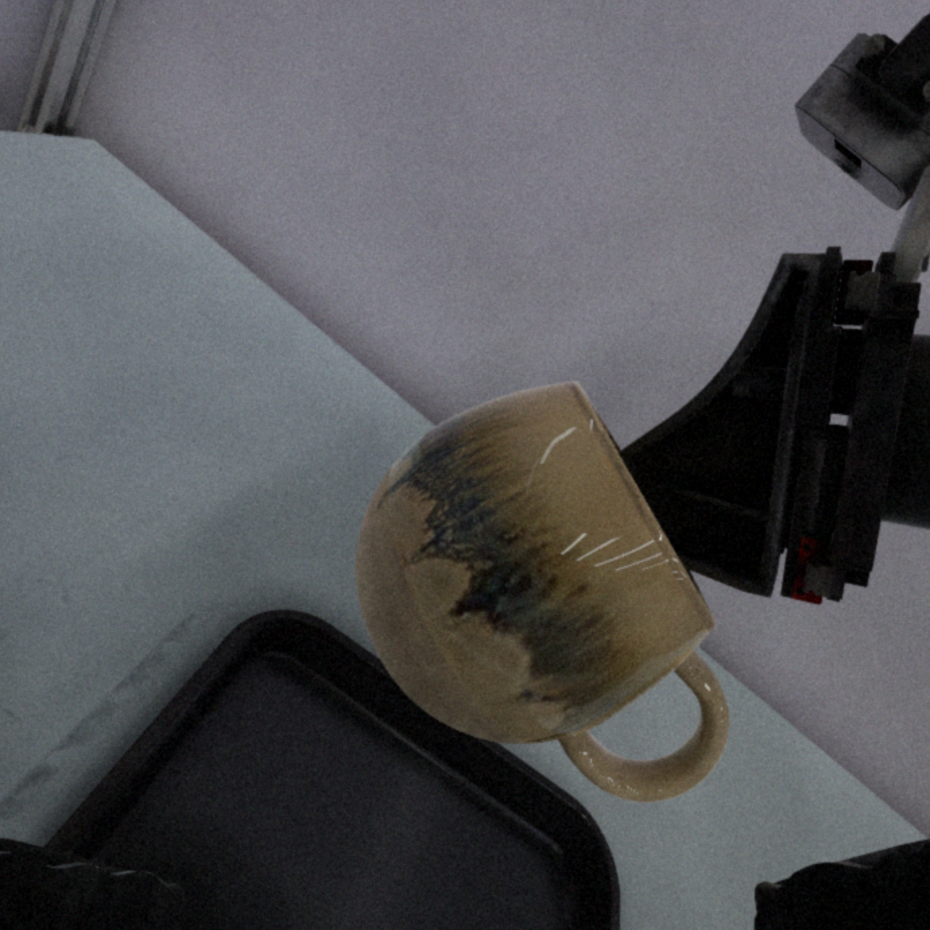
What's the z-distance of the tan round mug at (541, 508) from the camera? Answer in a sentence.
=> The tan round mug at (541, 508) has a depth from the camera of 15.0 cm.
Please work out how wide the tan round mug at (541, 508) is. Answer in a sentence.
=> The true width of the tan round mug at (541, 508) is 8.1 cm.
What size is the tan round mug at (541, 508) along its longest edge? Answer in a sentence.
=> The longest side of the tan round mug at (541, 508) is approximately 13.6 cm.
